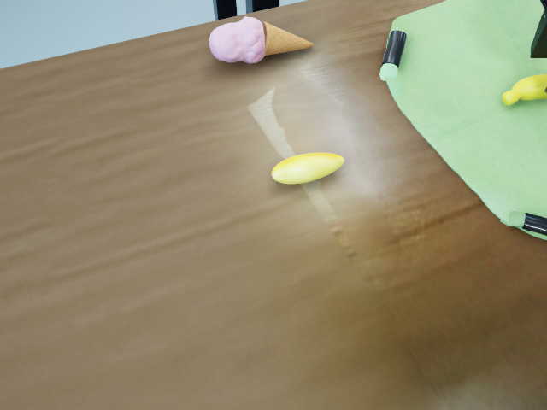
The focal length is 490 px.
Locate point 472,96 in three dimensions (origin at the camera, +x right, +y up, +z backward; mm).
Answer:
(182, 99, -450)

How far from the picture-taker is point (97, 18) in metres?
1.728

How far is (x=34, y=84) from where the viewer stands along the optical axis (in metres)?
0.462

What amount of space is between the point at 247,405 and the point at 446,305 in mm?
149

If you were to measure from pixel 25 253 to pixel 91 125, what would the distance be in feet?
0.423

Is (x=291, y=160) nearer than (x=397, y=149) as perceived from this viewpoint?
Yes

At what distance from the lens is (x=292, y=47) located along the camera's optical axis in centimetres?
47.5

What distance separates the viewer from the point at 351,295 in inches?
13.44

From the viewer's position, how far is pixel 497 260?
1.170ft

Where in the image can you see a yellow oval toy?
(298, 164)

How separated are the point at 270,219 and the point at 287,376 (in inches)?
4.63

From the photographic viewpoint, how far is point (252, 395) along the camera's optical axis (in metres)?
0.304

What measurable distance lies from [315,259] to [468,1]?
14.30 inches

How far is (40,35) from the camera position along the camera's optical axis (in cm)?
167.4

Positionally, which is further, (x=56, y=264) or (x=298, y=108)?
(x=298, y=108)

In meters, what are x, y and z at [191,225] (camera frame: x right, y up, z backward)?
(-0.063, -0.016, -0.373)

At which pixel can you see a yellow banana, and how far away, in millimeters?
[532,91], 433 millimeters

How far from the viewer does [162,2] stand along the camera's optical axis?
1.780 metres

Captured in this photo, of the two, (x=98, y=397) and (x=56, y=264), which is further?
(x=56, y=264)

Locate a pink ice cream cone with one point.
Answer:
(256,43)
